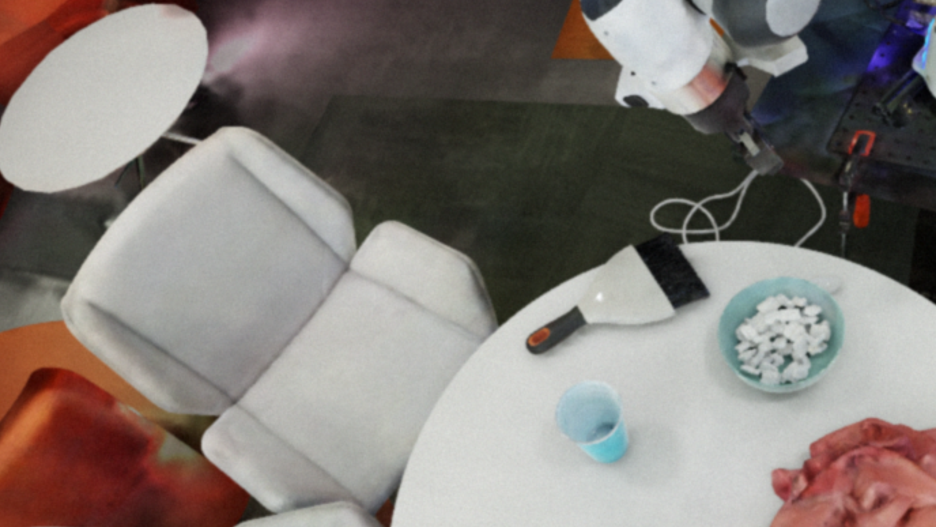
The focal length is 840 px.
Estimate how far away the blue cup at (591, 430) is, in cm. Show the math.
Physical span: about 11.8 cm
Edges: (584, 380), (596, 460)
Apparent span = sqrt((596 - 584)^2 + (460 - 380)^2) = 81 px
Distance from the camera = focal length * physical span / apparent span = 840 * 11.8 / 81 = 122.4 cm
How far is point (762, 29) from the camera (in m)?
0.725
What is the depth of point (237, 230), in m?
1.724
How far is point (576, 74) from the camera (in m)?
2.650
